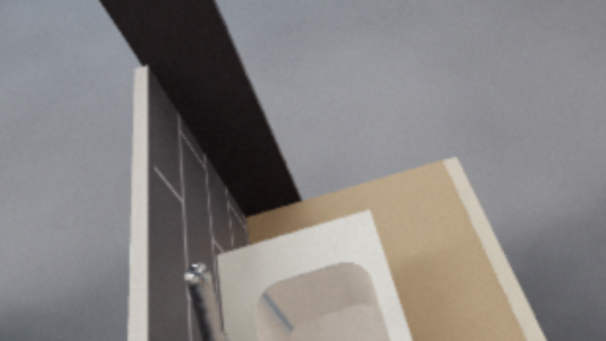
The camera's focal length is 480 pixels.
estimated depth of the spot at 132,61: 1.47 m
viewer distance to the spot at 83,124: 1.35 m
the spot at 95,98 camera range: 1.40 m
